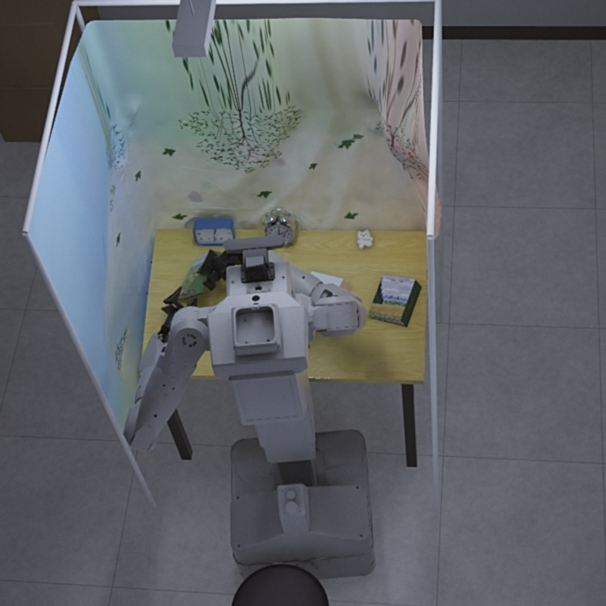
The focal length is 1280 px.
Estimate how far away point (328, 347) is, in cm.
438.2
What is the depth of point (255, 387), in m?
3.597
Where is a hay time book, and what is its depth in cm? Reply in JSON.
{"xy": [396, 310], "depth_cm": 439.6}
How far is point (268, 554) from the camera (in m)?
4.450
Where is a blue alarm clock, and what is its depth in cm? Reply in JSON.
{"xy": [216, 231], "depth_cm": 460.6}
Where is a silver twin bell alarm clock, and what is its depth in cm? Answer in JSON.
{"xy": [278, 225], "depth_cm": 455.3}
